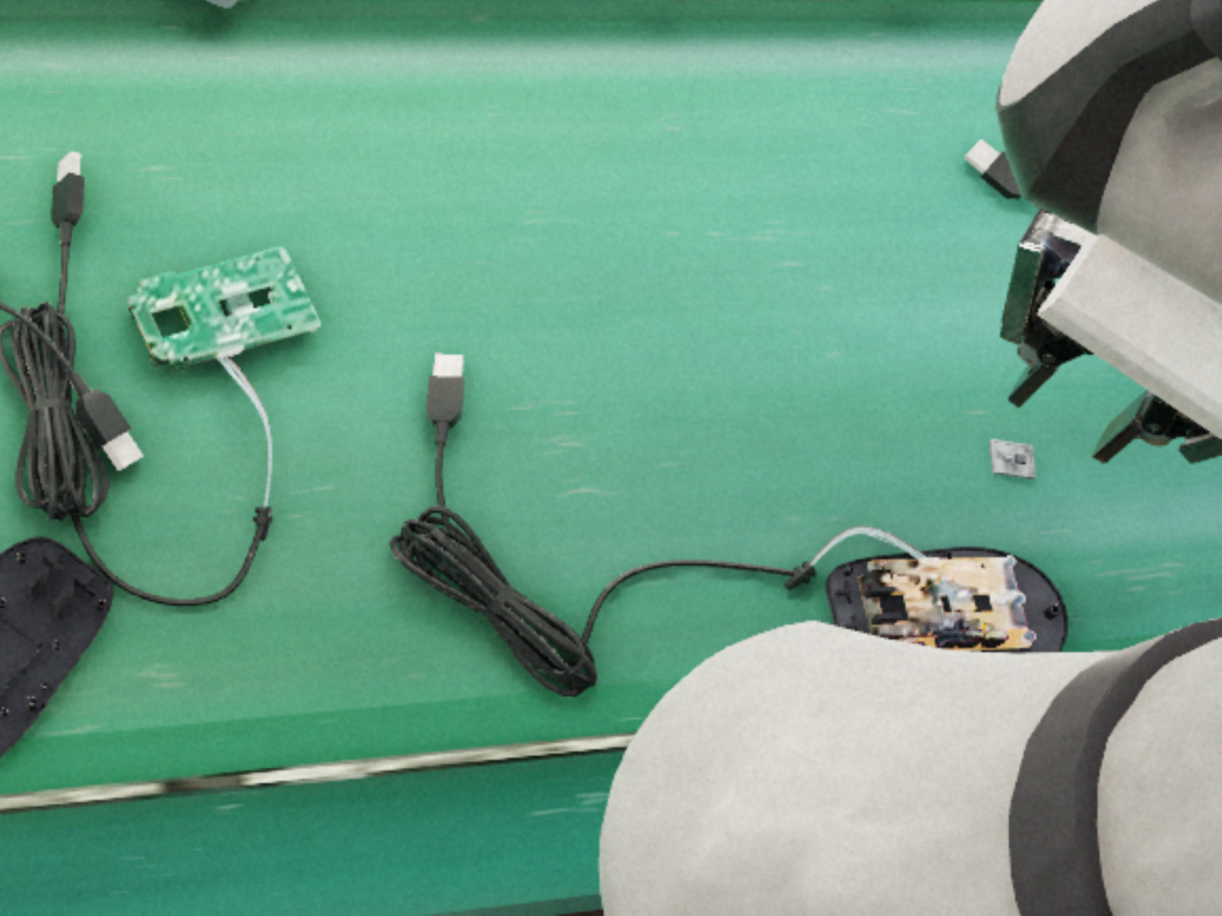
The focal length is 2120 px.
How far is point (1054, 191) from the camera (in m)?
0.660
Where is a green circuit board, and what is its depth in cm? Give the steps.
Position in the image: (247, 321)
Opposite edges: (141, 329), (303, 285)
Apparent span = sqrt((303 - 141)^2 + (329 - 285)^2) = 168 px
Actual span ≈ 7.6 cm
Distance = focal length * actual span / apparent span = 2120 * 7.6 / 168 = 95.9 cm
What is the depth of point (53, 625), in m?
0.843
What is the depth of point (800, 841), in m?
0.454
